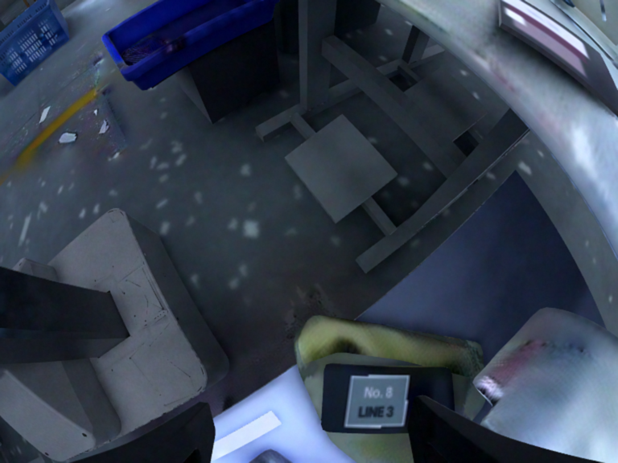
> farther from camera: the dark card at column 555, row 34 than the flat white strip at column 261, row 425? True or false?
false
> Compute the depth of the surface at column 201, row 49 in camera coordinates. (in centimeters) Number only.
67.4
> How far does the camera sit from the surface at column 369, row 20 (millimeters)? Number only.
1147
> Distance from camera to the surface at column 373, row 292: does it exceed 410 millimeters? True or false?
true
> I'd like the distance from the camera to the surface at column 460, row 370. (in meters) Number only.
0.274
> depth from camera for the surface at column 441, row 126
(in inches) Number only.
36.9
